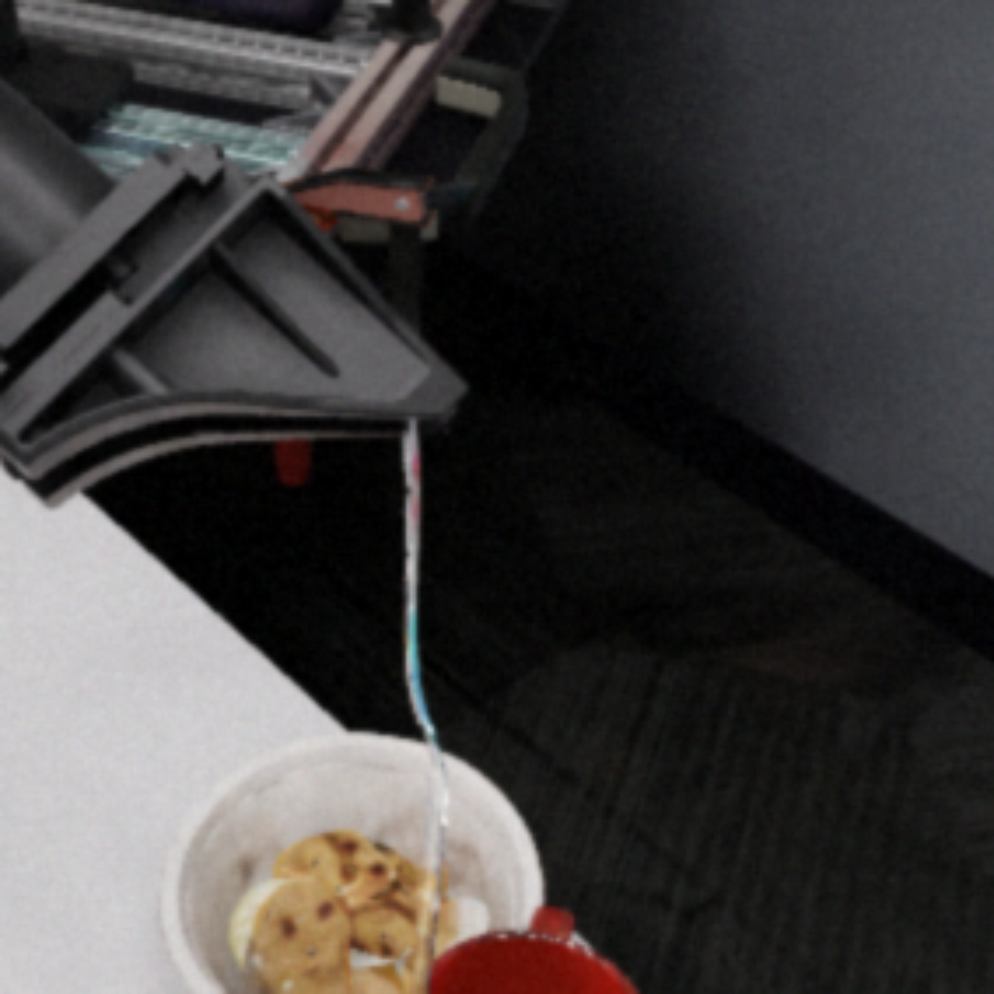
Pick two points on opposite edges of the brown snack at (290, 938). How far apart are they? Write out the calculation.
Actual size ≈ 4.4 cm
Opposite edges: (248, 938), (352, 938)
Size in pixels = 352 - 248 = 104 px
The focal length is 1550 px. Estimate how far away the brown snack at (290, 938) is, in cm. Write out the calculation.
Distance = focal length · actual size / size in pixels = 1550 · 4.4 / 104 = 65.6 cm
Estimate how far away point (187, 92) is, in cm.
109.3
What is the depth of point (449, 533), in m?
1.998
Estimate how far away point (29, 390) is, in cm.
39.1
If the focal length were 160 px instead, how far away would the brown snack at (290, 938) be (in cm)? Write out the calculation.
Distance = focal length · actual size / size in pixels = 160 · 4.4 / 104 = 6.8 cm
